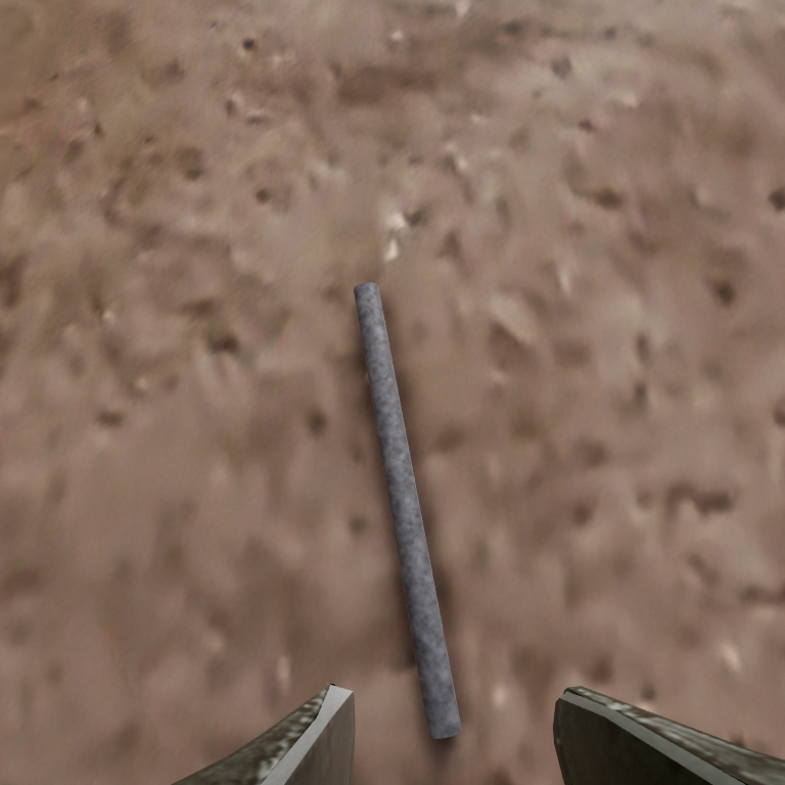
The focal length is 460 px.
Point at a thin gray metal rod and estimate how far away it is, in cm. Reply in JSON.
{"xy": [427, 662], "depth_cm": 13.6}
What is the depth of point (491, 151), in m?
0.21
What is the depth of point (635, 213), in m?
0.20
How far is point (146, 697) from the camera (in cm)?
14.1
